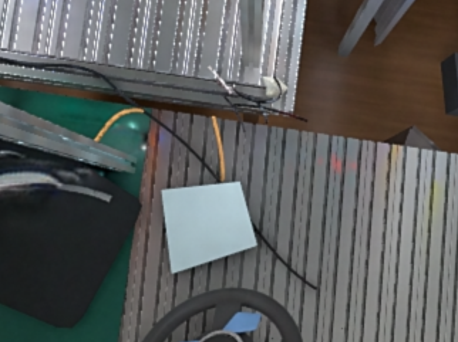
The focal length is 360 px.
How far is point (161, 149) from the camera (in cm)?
67.5
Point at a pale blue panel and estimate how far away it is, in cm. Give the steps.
Position in the image: (198, 219)
Edges: (166, 232), (247, 210)
Apparent span = sqrt((247 - 166)^2 + (232 - 210)^2) = 84 px
True span ≈ 15.0 cm
Distance = focal length * true span / apparent span = 360 * 15.0 / 84 = 64.3 cm
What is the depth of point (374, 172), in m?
0.701
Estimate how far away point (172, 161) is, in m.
0.685
